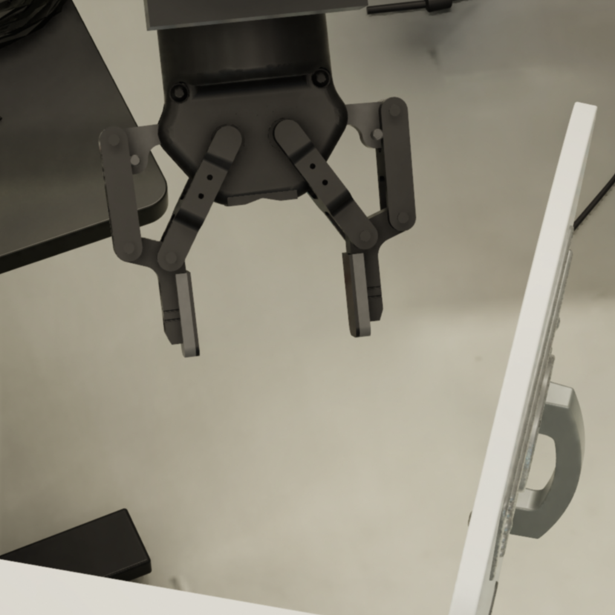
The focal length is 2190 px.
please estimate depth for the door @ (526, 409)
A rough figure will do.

81 cm

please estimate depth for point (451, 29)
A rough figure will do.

264 cm

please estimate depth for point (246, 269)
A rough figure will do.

242 cm

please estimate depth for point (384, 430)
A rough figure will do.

230 cm

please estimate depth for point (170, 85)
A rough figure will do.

95 cm

